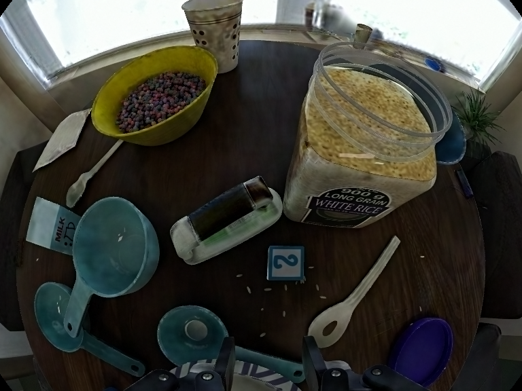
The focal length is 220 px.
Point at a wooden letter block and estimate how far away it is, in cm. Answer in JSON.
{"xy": [289, 267], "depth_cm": 17.4}
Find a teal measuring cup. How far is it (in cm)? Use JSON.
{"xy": [50, 299], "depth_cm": 15.5}
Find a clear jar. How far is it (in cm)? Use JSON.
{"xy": [340, 136], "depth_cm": 10.9}
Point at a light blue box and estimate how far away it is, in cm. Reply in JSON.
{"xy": [57, 235], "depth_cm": 16.4}
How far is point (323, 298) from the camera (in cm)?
19.0
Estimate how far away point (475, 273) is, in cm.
19.0
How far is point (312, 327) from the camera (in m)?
0.178
